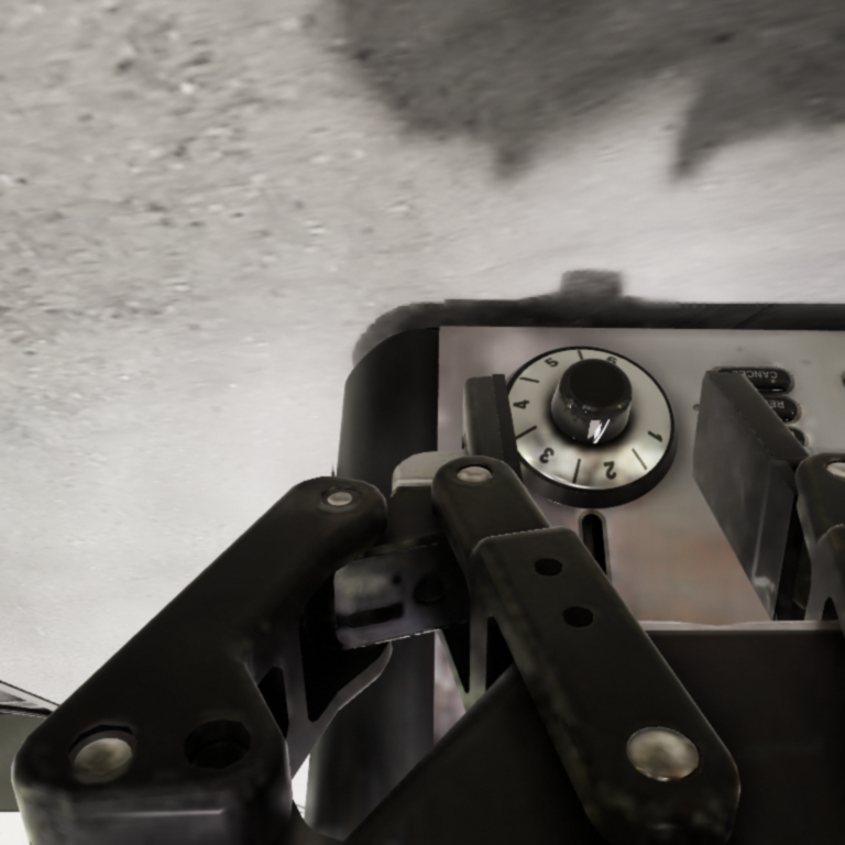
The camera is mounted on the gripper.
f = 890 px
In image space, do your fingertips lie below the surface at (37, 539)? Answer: No.
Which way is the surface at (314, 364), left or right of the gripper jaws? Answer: For the surface at (314, 364), it's left.
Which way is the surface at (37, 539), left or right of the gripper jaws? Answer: For the surface at (37, 539), it's left.
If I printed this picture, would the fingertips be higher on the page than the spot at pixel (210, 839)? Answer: Yes.
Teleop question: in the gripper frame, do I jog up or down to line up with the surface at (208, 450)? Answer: Go down.
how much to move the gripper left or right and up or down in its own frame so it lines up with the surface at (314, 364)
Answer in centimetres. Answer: Go 7.3 cm to the left and 4.4 cm down.
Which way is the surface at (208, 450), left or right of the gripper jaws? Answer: For the surface at (208, 450), it's left.
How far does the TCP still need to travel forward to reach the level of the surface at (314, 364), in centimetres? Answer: Roughly 14.0 cm ahead of the tips.
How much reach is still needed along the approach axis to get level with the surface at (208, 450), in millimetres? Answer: That'd be 175 mm.
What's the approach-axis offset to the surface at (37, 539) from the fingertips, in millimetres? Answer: About 229 mm along the axis.
